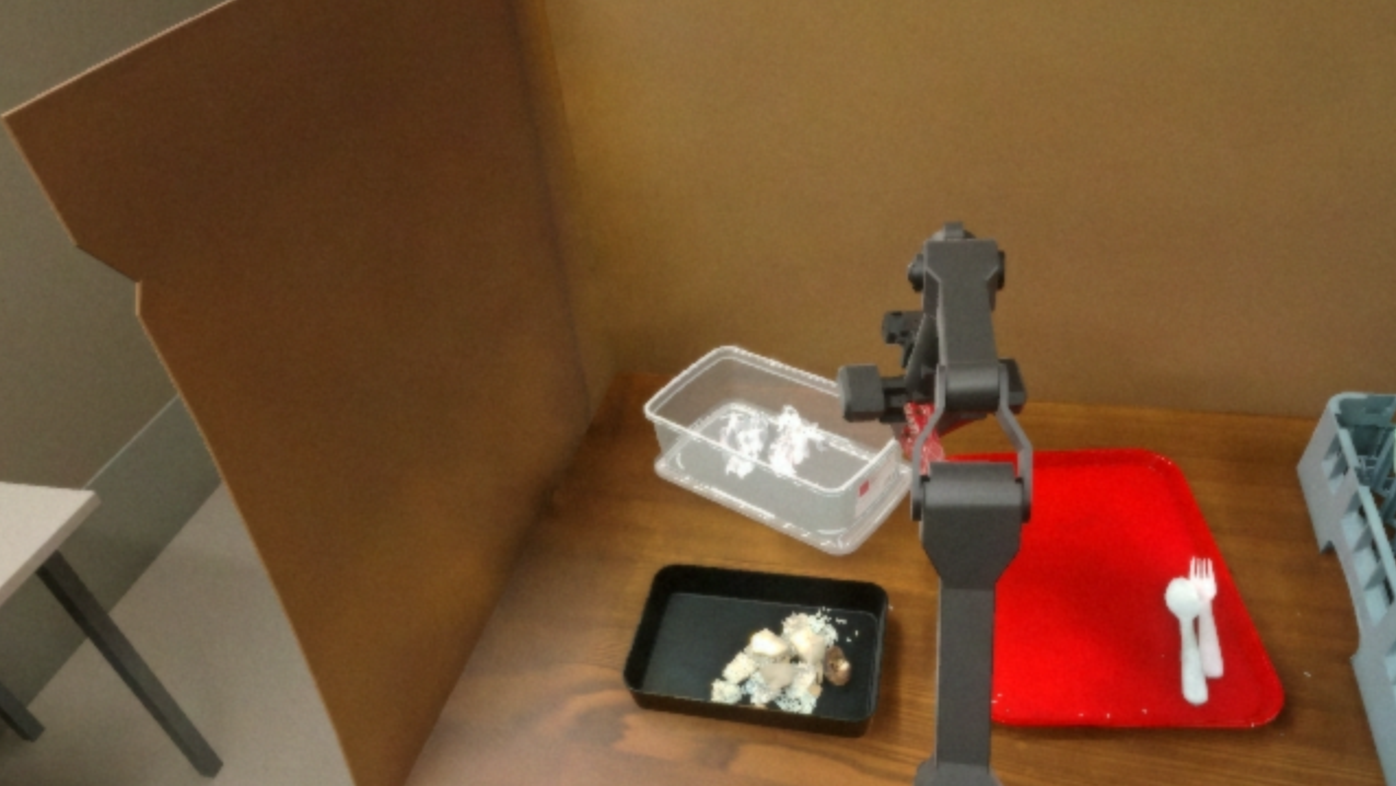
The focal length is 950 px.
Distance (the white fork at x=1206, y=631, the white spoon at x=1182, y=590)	5.9 cm.
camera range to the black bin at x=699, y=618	112.5 cm.
